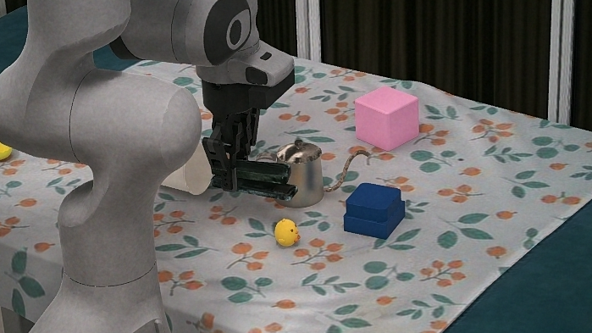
1. From this vantage point, how far off is the black stapler at (x=249, y=180)? (in m)
2.27
2. Could you estimate how far the blue square block at (x=364, y=217) is from the camera? (in m)
2.25
3. In this picture, how far from the camera is the yellow toy bird at (x=282, y=234)? (in m)
2.23
4. The spot at pixel (x=536, y=3) is further than the silver metal pitcher at (x=306, y=176) by how much? (in m)
0.56
